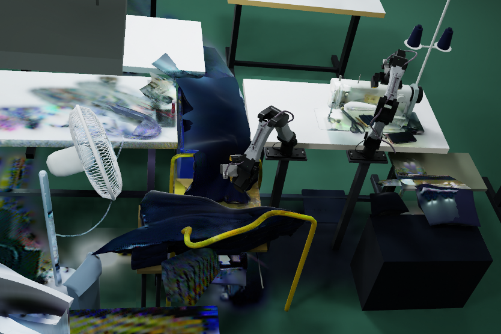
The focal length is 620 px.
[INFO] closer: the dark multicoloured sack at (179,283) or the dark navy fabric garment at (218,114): dark multicoloured sack
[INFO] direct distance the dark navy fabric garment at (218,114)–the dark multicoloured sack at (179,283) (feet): 3
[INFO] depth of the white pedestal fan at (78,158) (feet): 8
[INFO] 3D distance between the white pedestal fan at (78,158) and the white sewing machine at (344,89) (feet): 4
